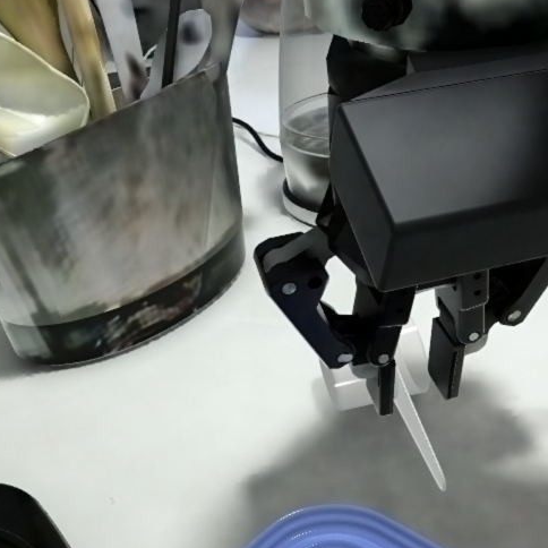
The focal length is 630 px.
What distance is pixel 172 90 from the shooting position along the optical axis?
364 mm

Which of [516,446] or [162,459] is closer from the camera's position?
[516,446]

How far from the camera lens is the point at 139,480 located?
1.050ft

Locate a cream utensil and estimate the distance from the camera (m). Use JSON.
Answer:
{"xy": [15, 79], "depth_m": 0.362}

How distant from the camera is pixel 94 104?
1.300 ft

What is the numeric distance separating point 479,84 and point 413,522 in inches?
8.29

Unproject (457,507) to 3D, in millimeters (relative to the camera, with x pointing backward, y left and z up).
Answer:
(-284, -83, -105)

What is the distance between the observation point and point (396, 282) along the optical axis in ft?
0.42

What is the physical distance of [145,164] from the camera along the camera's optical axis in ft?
1.20

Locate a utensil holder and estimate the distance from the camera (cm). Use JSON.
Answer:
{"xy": [168, 208], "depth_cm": 38.9}

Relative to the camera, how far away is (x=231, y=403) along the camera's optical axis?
0.36 meters

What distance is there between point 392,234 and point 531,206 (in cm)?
2.8

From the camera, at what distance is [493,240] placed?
12.5 cm

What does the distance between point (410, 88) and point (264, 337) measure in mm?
289

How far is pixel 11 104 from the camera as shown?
0.37 m

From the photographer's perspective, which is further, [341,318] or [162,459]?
[162,459]

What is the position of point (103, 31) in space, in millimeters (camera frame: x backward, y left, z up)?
(-1246, 335, 478)

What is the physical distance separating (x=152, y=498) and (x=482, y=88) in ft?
0.83

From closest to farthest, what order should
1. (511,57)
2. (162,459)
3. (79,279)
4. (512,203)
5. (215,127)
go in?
(512,203) < (511,57) < (162,459) < (79,279) < (215,127)
